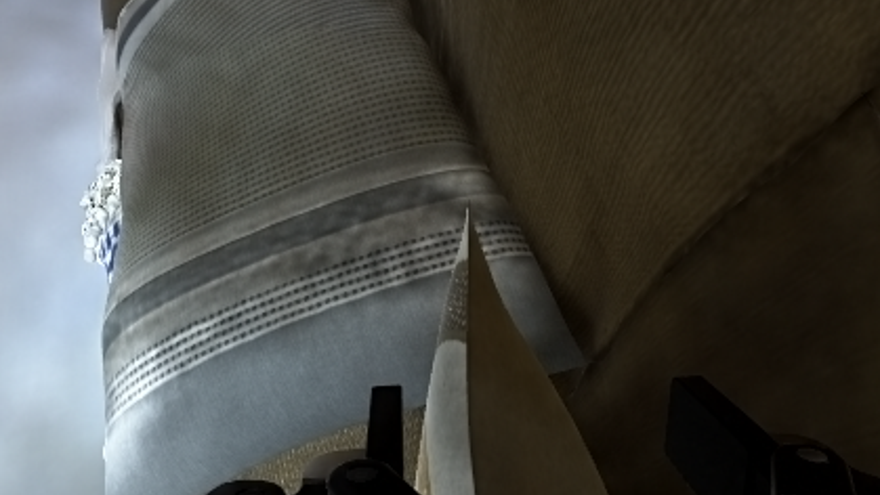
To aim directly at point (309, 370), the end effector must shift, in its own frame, down.
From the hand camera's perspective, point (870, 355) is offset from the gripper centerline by 0.8 cm up.
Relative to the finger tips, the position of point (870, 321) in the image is higher.
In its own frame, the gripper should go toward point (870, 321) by 9.4 cm right and 1.6 cm up.
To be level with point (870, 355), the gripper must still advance 1.3 cm.
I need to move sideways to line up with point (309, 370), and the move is 8.5 cm left.
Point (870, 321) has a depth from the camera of 18.3 cm.
